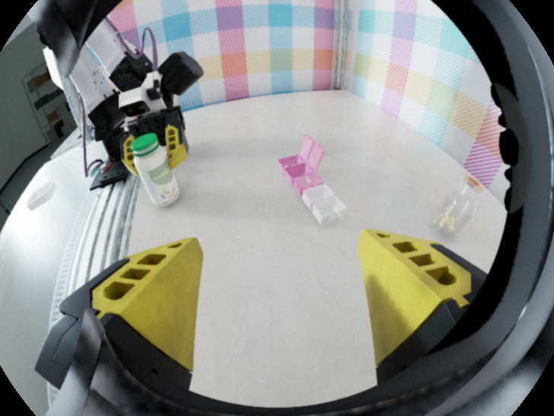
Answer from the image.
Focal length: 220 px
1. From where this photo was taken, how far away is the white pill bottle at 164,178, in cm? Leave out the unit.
28.1
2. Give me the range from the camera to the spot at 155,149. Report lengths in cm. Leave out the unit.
25.1
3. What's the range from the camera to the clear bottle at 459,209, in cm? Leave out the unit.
21.1
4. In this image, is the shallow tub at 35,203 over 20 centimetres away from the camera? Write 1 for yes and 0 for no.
1
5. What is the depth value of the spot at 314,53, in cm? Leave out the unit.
68.1
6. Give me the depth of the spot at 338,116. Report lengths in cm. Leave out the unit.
54.4
